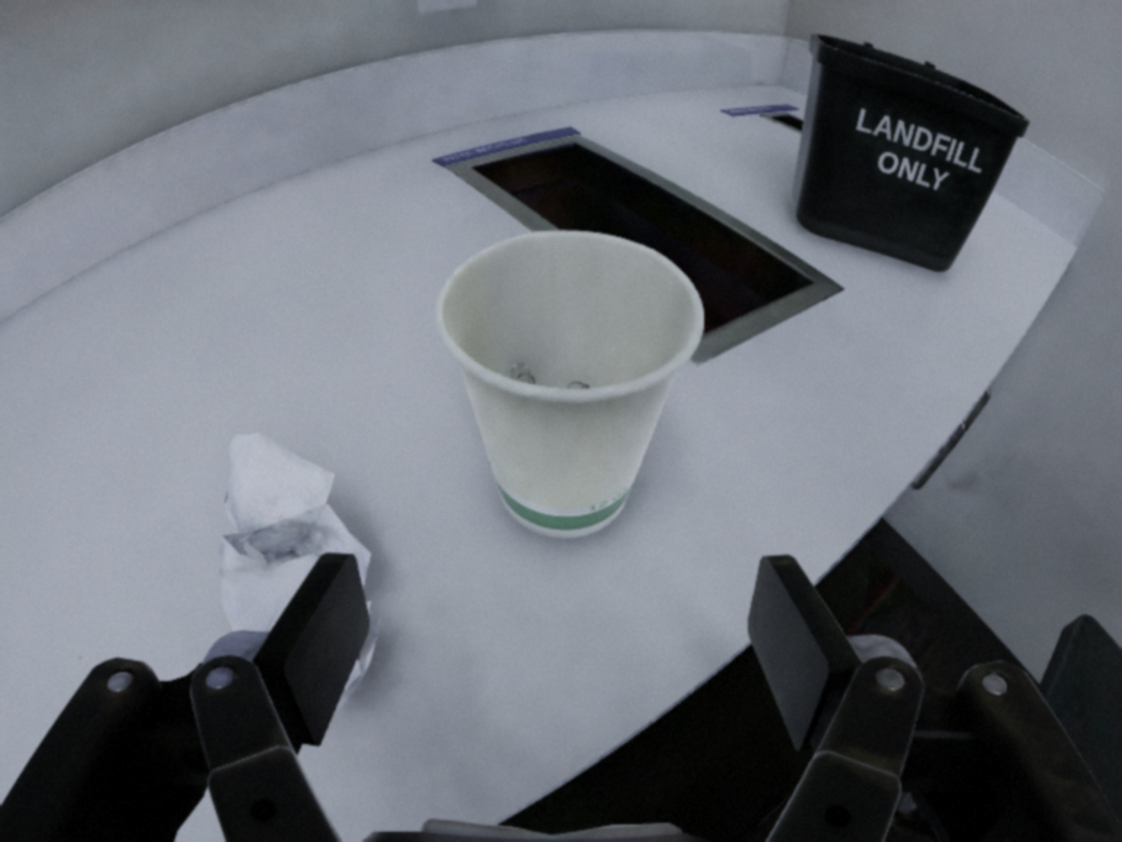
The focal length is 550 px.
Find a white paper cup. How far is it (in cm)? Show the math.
Location: (624, 345)
Opposite edges: (536, 231), (633, 482)
Size in pixels = √((633 − 536)² + (482 − 231)²) = 269 px
Actual size ≈ 10.4 cm
Depth = focal length × actual size ÷ size in pixels = 550 × 10.4 ÷ 269 = 21.3 cm
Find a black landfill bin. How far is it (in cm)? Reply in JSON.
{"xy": [902, 132], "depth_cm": 32.1}
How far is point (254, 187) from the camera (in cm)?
49.1
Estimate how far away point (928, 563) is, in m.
1.01
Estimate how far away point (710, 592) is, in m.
0.22
